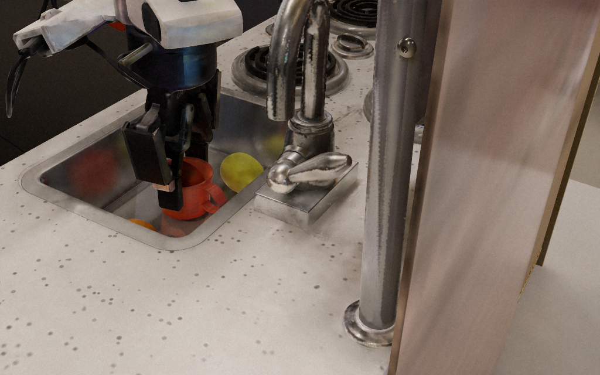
which one closer to camera, the faucet at pixel (286, 21) or the tap lever at pixel (296, 167)?
A. the tap lever
B. the faucet
B

How far back from the lens is the stove knob at pixel (347, 40)?
A. 49 inches
B. 33 inches
B

Where along the depth axis is pixel (479, 353), counting from the camera?
A. 21 inches
B. 34 inches
B

Measure how far the tap lever at pixel (296, 167) and the stove knob at pixel (347, 40) are from each other.
A. 30 inches
B. 14 inches
B

What's the camera depth reading for pixel (248, 151)?
A. 30 inches
B. 46 inches
C. 19 inches
A

Of pixel (4, 126) and pixel (469, 179), which one is farther from the camera?
A. pixel (4, 126)
B. pixel (469, 179)
A

